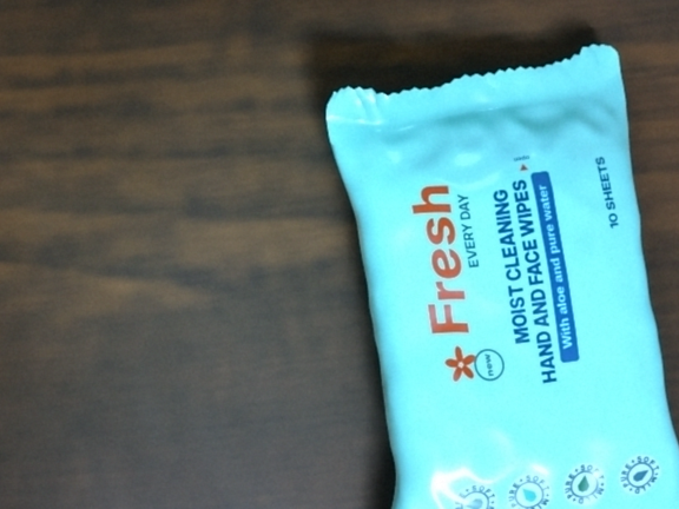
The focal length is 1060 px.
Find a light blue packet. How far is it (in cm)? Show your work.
Location: (528, 207)
Edges: (373, 323), (645, 276)
Size in the image = sqrt((645 - 373)^2 + (323 - 276)^2) = 276 px
Real size ≈ 6.7 cm
Distance from the camera = focal length * real size / size in the image = 1060 * 6.7 / 276 = 25.7 cm
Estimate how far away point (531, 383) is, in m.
0.250
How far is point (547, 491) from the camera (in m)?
0.252
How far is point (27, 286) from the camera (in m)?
0.277
